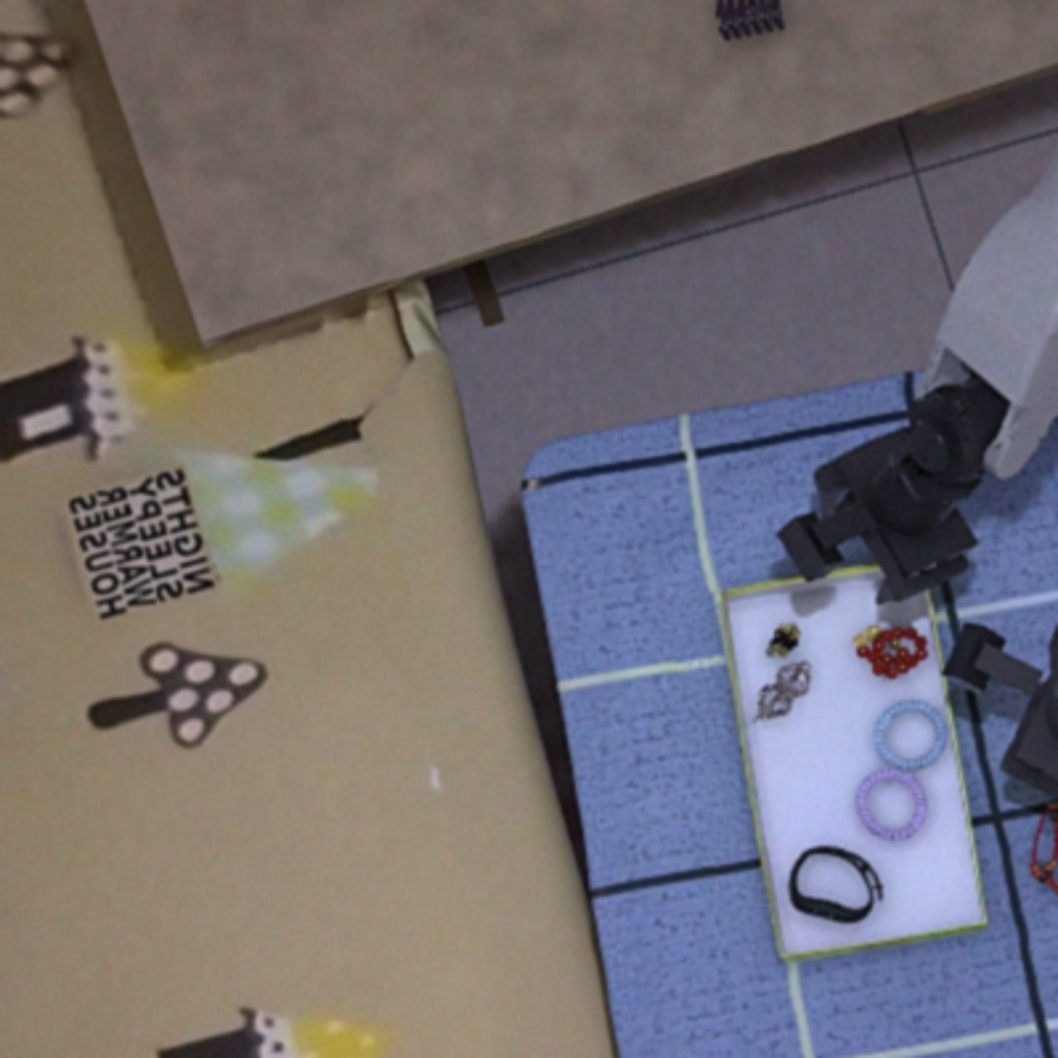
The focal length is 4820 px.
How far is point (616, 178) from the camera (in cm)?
351.7
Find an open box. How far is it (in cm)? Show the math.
Position in the image: (836, 714)
Edges: (748, 777), (956, 742)
Size in pixels = √((956 - 748)² + (777 - 742)²) = 211 px
Real size ≈ 15.8 cm
Depth = focal length · real size / size in pixels = 4820 · 15.8 / 211 = 360.9 cm
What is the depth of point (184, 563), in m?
3.737
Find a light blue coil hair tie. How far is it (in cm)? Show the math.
Position in the image: (897, 762)
Edges: (875, 735), (946, 735)
Size in pixels = 946 - 875 = 71 px
Real size ≈ 5.3 cm
Depth = focal length · real size / size in pixels = 4820 · 5.3 / 71 = 359.8 cm
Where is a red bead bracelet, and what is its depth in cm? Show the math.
Position in the image: (894, 669)
Edges: (869, 662), (915, 628)
Size in pixels = √((915 - 869)² + (662 - 628)²) = 57 px
Real size ≈ 4.5 cm
Depth = focal length · real size / size in pixels = 4820 · 4.5 / 57 = 380.5 cm
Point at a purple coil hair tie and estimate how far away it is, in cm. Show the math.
Position in the image: (924, 804)
Edges: (864, 777), (917, 829)
Size in pixels = √((917 - 864)² + (829 - 777)²) = 74 px
Real size ≈ 5.6 cm
Depth = focal length · real size / size in pixels = 4820 · 5.6 / 74 = 364.8 cm
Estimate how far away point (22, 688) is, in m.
3.722
